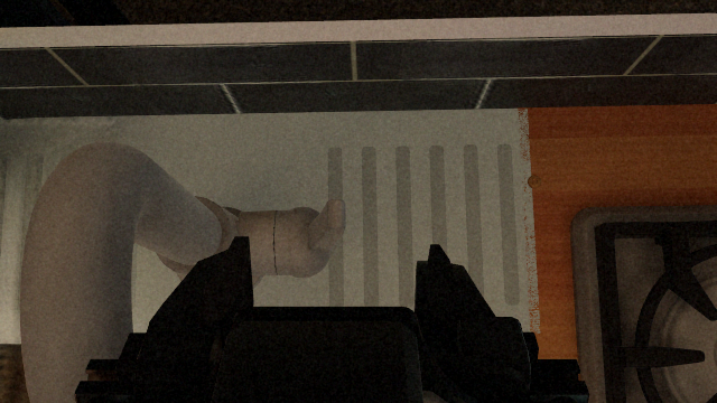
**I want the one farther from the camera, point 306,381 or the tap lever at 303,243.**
The tap lever at 303,243.

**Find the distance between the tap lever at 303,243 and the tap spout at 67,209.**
About 0.166 m.

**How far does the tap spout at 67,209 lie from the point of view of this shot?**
About 0.194 m.

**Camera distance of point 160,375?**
About 0.145 m.

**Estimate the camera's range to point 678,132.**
About 0.419 m.

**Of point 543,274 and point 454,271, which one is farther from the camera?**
Point 543,274.

